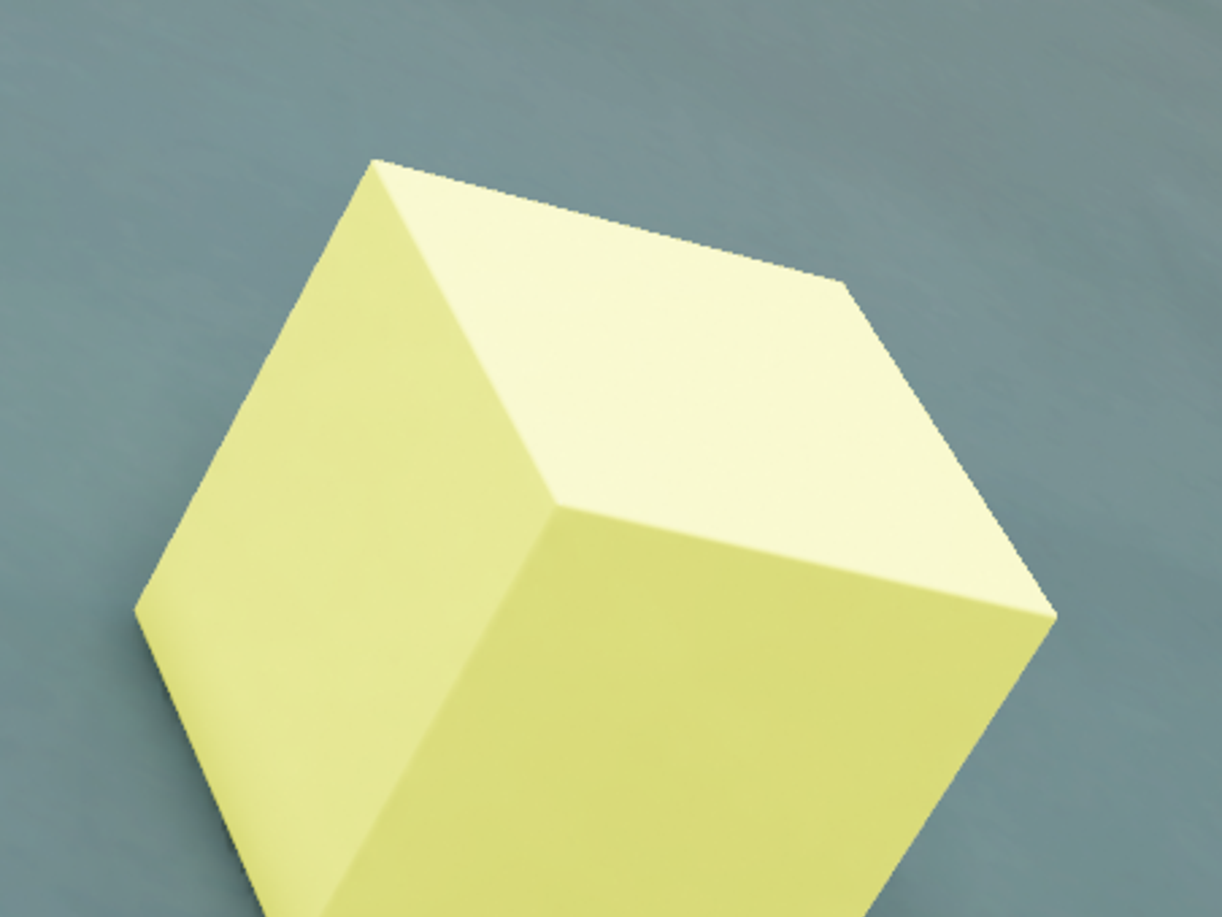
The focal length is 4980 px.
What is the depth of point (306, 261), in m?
0.419
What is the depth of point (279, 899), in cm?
33.5
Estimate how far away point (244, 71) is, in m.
0.444
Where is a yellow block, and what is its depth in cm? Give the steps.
Pixel: (585, 588)
Opposite edges: (221, 445), (927, 818)
Span in pixels = √((927 - 221)² + (818 - 445)²) = 798 px
Actual span ≈ 5.6 cm
Distance from the camera = focal length · actual span / span in pixels = 4980 · 5.6 / 798 = 34.9 cm
